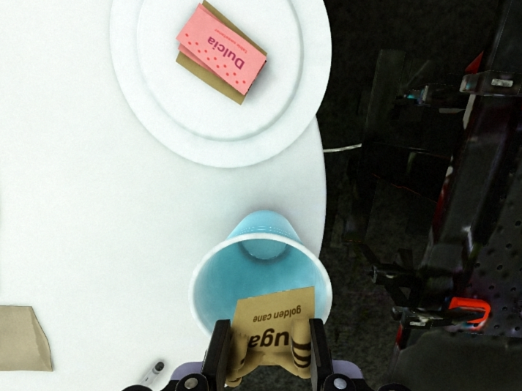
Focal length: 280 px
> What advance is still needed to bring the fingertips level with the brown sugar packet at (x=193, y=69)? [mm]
135 mm.
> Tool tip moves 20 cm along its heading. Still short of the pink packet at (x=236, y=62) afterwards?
No.
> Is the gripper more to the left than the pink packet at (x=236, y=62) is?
No.
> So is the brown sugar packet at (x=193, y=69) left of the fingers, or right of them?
Left.
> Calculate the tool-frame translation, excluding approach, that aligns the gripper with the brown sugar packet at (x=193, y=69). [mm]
Left 65 mm / up 152 mm.
